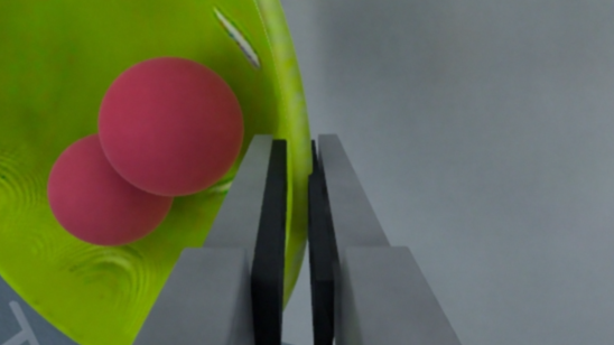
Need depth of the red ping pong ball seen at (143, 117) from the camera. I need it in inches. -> 3.4 inches, roughly.
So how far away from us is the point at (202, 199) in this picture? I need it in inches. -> Estimated at 5.4 inches.
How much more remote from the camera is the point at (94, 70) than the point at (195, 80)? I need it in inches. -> Approximately 1.7 inches.
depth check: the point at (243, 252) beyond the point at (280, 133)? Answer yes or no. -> no
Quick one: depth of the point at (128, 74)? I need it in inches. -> The camera is 3.6 inches from the point at (128, 74).
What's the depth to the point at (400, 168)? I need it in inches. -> It's about 9.2 inches away.
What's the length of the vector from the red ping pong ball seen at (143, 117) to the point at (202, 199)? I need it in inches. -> My estimate is 2.2 inches.
